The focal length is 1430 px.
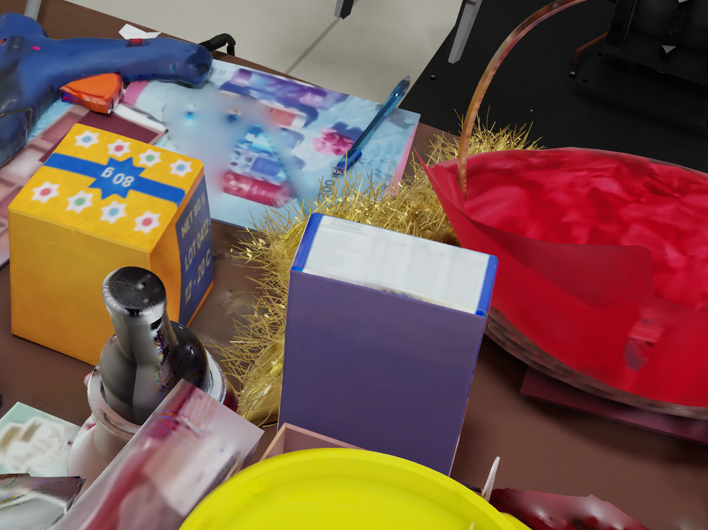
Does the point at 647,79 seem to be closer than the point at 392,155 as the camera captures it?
No

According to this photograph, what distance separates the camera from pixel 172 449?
67.7cm

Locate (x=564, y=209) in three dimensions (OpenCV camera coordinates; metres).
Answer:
(0.127, -0.034, 0.862)

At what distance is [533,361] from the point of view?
2.949 feet

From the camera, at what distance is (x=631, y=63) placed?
1.694 meters

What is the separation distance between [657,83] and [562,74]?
111 millimetres

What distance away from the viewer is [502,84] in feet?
5.453

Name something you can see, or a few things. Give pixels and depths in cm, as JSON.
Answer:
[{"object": "blue pen", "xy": [398, 90], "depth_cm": 108.9}, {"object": "blue hot glue gun", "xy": [94, 75], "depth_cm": 105.4}, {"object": "gold tinsel garland", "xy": [267, 398], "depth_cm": 84.3}]

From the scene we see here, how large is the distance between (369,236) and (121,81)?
0.413 meters

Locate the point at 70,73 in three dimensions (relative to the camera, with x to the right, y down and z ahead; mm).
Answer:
(-208, -141, 1048)

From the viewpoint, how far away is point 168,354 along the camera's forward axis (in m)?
0.700

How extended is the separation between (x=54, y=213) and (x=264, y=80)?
0.315 metres

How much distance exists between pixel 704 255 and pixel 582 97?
0.842 m

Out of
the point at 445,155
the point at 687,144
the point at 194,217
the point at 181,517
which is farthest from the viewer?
the point at 687,144

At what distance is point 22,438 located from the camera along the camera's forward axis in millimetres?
825

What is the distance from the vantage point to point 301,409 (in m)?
0.764

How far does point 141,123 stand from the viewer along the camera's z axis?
1033 mm

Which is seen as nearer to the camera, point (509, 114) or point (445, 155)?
point (445, 155)
